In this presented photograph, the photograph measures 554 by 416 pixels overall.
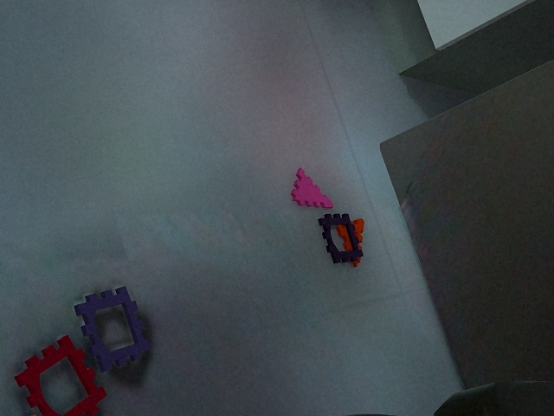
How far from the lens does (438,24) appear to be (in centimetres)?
105.2

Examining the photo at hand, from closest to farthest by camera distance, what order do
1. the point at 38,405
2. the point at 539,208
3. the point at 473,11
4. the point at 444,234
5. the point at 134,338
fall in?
the point at 38,405 → the point at 134,338 → the point at 539,208 → the point at 444,234 → the point at 473,11

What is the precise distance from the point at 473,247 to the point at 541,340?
0.123m

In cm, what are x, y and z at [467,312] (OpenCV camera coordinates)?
(21.6, 11.8, 91.8)

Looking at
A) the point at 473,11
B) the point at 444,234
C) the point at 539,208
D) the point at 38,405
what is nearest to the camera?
the point at 38,405

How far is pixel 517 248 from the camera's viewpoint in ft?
2.899

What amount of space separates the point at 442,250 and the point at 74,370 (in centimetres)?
53.4

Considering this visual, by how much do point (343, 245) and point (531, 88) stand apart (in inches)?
10.61

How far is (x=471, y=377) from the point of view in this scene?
0.916 m

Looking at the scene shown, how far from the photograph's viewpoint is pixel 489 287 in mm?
902

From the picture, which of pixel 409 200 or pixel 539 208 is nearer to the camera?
pixel 539 208

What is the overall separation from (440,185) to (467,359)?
0.199m

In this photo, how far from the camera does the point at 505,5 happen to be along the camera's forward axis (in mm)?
1001

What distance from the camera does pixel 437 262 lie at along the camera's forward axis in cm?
93.7

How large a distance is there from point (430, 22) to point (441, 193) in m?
0.259

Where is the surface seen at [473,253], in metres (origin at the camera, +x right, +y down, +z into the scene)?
(0.221, 0.051, 0.912)

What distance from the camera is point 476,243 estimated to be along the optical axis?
91.0 cm

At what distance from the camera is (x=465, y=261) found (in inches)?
36.13

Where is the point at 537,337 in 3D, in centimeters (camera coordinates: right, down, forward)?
(28.1, 14.0, 87.3)

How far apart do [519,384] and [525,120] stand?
0.625 metres

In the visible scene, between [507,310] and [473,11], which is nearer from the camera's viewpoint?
[507,310]

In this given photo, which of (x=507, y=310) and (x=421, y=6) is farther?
(x=421, y=6)

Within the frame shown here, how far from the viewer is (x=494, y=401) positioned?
276 mm
